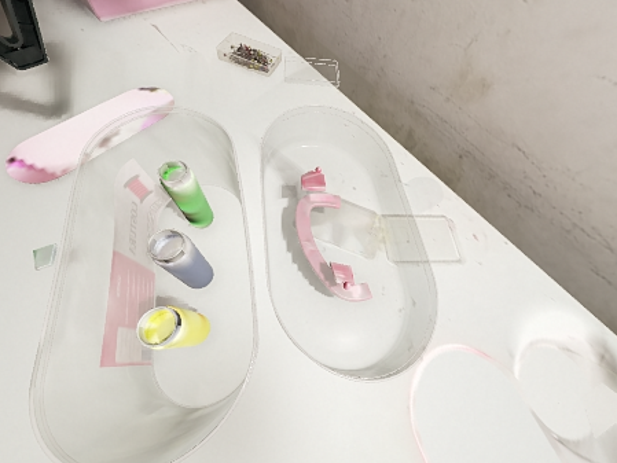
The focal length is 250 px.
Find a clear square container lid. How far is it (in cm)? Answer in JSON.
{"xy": [303, 70], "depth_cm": 27.4}
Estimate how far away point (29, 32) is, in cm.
11.6
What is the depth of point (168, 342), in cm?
9.5
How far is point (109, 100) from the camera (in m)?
0.22
